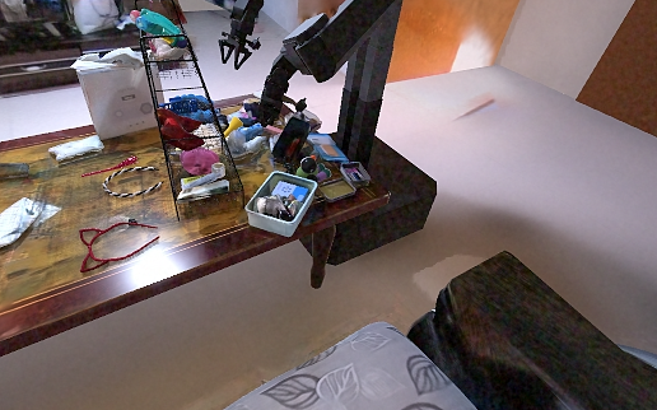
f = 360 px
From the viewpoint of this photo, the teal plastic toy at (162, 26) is 78cm away.
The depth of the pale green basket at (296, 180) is 103cm.
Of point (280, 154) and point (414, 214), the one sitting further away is point (414, 214).
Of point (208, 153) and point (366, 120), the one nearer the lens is point (208, 153).
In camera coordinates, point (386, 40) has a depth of 121cm.
